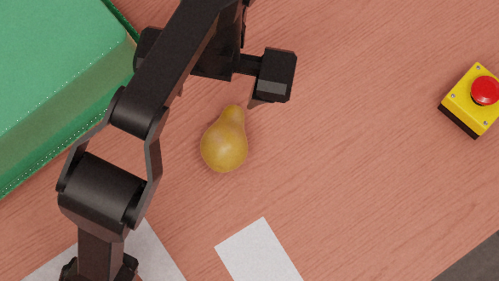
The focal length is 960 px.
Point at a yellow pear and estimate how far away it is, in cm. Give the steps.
Location: (218, 153)
Endpoints: (223, 108), (223, 172)
Size in the image = 172 − 108 = 64 px
Physical size ≈ 8.9 cm
Depth = focal length × physical size / size in the image = 960 × 8.9 / 64 = 133.5 cm
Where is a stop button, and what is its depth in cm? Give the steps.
Location: (480, 91)
Endpoints: (456, 124), (496, 77)
Size in the image = √((496 − 456)² + (124 − 77)²) = 62 px
Physical size ≈ 8.5 cm
Depth = focal length × physical size / size in the image = 960 × 8.5 / 62 = 131.6 cm
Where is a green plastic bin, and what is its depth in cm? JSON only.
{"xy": [10, 52], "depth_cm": 120.4}
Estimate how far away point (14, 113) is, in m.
1.18
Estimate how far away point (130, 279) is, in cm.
109.4
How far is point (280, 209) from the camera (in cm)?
127.1
